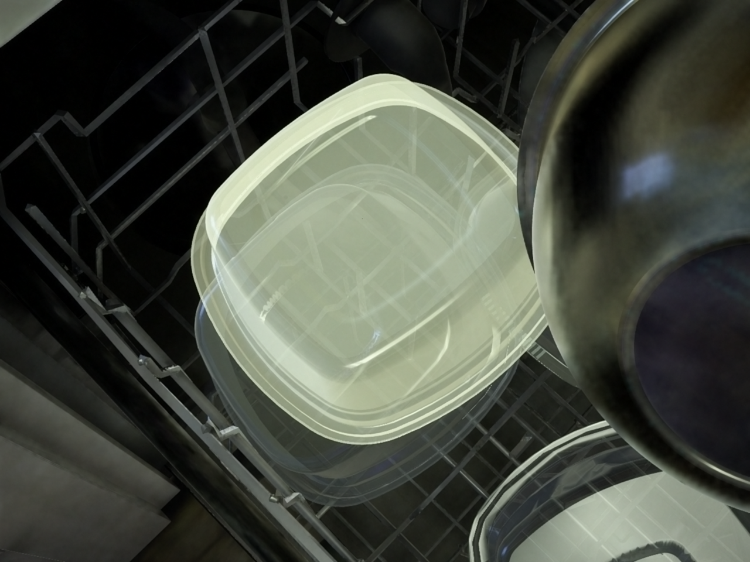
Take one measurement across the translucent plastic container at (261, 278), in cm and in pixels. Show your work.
True span ≈ 16.5 cm
Edge pixels: (281, 130), (482, 390)
Span in the image = √((482 − 281)² + (390 − 130)²) = 329 px
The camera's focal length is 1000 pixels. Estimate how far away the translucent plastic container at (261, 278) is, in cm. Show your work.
Distance = focal length × true span / span in the image = 1000 × 16.5 / 329 = 50.2 cm
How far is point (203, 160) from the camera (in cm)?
107.4
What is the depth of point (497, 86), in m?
1.111
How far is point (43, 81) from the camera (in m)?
1.117
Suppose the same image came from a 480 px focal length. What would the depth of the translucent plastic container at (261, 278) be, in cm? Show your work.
Distance = focal length × true span / span in the image = 480 × 16.5 / 329 = 24.1 cm
